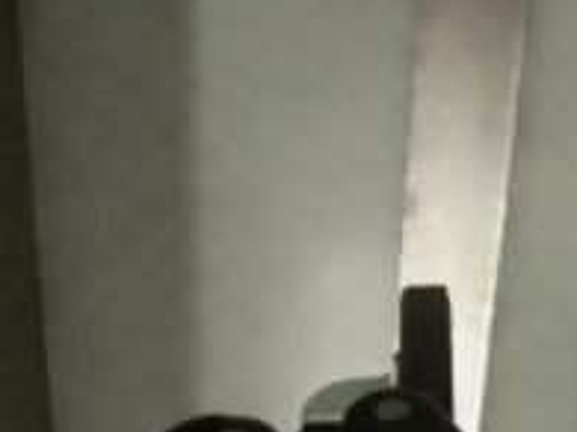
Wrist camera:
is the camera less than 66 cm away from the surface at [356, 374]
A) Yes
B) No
A
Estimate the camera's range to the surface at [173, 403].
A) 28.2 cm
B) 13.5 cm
A
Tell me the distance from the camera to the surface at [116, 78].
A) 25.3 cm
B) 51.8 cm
A
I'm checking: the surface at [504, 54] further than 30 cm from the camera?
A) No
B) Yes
A
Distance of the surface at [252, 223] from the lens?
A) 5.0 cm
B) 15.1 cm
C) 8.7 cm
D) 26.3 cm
D
